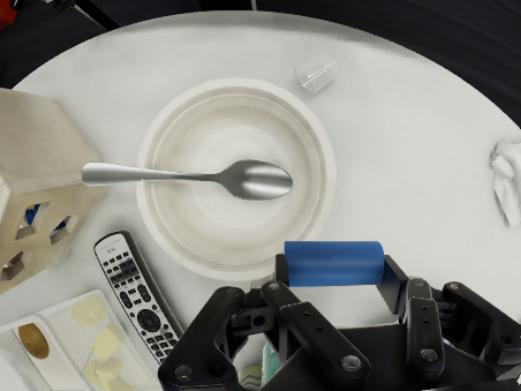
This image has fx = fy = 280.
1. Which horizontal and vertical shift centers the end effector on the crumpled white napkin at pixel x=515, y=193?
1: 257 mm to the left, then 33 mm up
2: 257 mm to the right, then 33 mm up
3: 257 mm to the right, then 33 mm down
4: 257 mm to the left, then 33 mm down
2
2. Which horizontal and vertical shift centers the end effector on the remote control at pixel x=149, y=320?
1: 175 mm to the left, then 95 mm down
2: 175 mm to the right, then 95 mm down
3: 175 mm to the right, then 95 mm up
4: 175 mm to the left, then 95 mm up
1
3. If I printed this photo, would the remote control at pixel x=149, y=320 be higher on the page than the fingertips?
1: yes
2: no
2
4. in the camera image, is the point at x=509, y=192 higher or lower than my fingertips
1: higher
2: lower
1
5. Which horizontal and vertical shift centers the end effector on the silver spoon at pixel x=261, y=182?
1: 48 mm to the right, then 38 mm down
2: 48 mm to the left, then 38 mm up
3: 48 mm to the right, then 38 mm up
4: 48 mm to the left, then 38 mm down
2
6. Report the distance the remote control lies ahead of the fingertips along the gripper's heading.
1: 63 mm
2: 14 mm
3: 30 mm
1
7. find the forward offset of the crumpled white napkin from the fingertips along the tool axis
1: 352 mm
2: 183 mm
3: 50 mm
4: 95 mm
4
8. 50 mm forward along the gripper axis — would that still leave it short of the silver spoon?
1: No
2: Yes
2
